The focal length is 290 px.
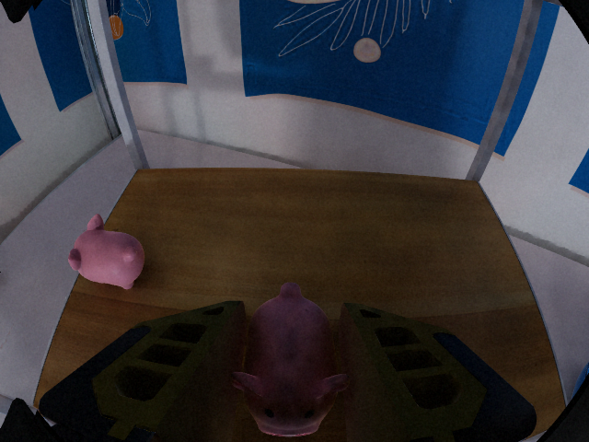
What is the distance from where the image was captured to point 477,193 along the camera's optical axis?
20.0 centimetres

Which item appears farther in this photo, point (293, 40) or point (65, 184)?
point (65, 184)

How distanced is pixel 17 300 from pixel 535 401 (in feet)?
1.91

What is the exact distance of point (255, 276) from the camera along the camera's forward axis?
0.491 ft

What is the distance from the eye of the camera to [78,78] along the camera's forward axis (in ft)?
1.61

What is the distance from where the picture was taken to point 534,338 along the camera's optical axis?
11.6 cm

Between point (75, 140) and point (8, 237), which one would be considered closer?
point (8, 237)

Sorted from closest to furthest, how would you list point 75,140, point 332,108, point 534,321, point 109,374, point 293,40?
point 109,374, point 534,321, point 293,40, point 332,108, point 75,140

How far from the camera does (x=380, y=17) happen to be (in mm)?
295

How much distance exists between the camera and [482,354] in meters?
0.12

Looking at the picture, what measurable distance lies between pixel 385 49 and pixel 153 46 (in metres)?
0.43

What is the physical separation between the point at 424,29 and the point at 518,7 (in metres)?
0.13

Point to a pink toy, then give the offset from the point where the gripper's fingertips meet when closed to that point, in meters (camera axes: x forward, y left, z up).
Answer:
[299, 337], offset (-0.013, -0.002, -0.003)

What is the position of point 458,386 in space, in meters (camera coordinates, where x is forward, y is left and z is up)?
(0.044, -0.032, -0.032)

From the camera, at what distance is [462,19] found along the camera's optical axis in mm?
251

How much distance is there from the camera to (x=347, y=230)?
0.565 feet

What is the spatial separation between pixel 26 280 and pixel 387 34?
63.9 cm

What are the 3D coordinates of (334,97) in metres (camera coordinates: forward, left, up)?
(0.404, -0.060, 0.185)
